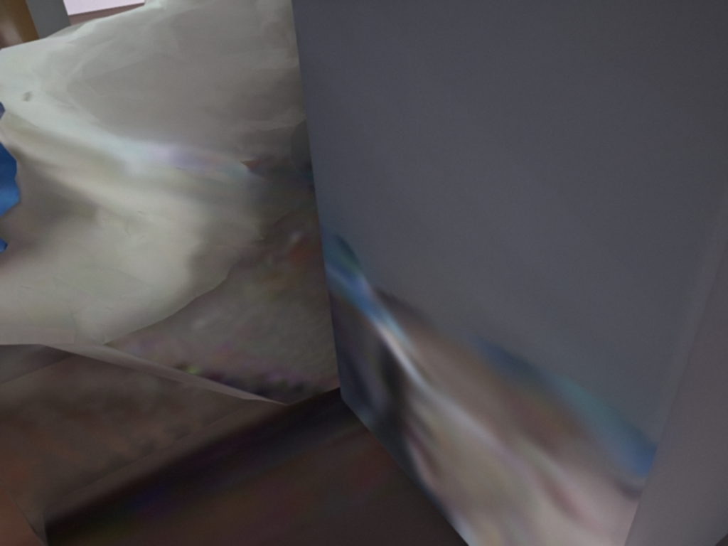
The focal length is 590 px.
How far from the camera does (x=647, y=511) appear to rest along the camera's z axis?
0.16 meters

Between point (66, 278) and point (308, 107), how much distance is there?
0.13m

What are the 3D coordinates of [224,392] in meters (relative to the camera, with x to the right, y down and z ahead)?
(-0.075, 0.064, 0.317)

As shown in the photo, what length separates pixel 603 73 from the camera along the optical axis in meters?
0.11

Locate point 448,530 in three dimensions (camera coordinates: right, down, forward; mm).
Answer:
(37, 113, 257)

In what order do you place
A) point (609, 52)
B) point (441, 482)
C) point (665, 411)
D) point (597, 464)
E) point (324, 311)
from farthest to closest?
point (324, 311), point (441, 482), point (597, 464), point (665, 411), point (609, 52)

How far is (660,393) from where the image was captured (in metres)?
0.13

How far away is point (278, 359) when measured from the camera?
29.8 cm

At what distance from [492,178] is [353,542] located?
0.589ft

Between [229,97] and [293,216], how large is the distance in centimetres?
6.0

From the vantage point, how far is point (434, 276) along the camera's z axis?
0.19 meters

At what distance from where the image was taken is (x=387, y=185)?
0.647ft

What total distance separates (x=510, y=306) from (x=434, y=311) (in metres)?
0.04

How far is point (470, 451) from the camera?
0.22m

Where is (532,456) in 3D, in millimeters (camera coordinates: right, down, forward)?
(52, 57, 183)

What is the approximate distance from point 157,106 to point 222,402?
0.568ft

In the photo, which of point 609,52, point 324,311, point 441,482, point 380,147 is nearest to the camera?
point 609,52

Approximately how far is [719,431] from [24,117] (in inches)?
10.11

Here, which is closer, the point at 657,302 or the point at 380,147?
the point at 657,302

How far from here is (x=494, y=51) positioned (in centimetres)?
13.5

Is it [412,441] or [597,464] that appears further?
[412,441]

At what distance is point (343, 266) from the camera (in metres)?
0.25

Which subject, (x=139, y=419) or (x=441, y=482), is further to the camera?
(x=139, y=419)
